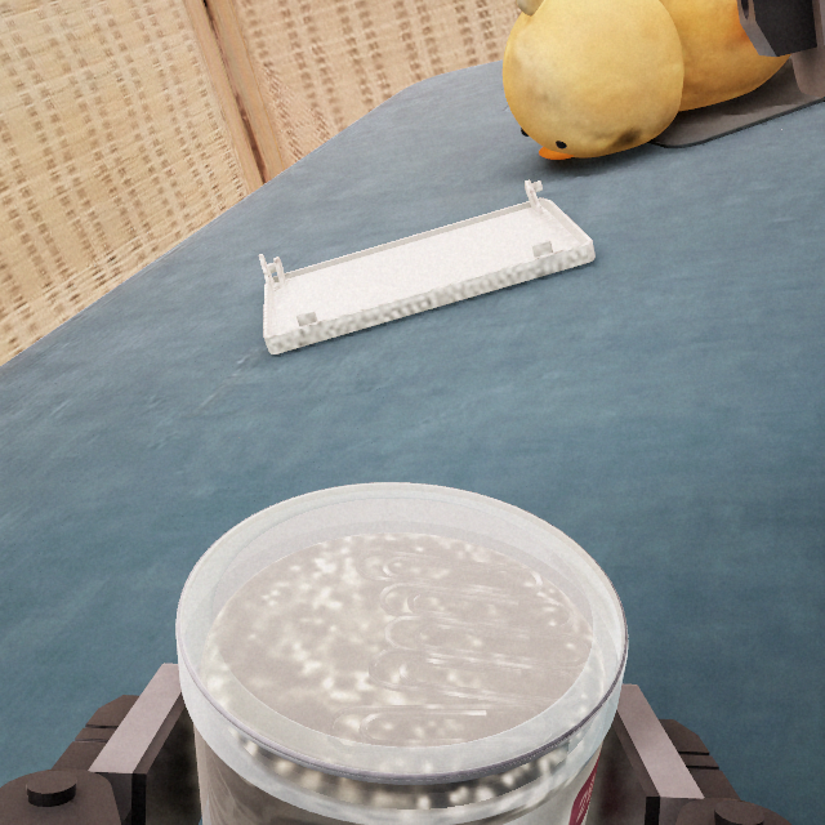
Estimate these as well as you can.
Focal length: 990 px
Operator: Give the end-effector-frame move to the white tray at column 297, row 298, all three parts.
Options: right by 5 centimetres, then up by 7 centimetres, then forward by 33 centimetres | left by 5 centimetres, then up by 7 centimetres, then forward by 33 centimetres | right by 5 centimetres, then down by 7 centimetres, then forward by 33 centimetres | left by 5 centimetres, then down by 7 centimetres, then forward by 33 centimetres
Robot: left by 5 centimetres, then up by 7 centimetres, then forward by 33 centimetres
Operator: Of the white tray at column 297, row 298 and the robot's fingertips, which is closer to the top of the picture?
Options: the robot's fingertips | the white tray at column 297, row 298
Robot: the white tray at column 297, row 298
